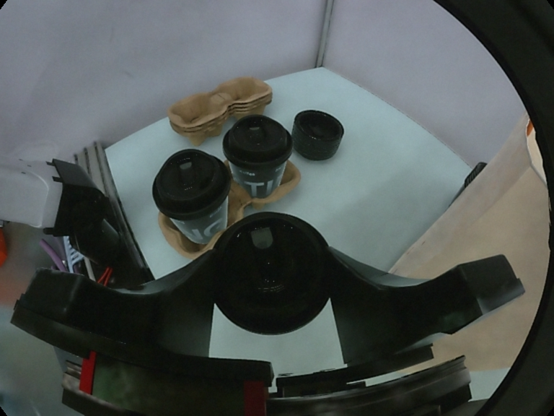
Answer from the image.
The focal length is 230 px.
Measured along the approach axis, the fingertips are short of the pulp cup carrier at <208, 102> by 37 cm.
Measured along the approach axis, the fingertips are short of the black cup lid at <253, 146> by 15 cm.
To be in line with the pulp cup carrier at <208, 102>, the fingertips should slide 11 cm left.
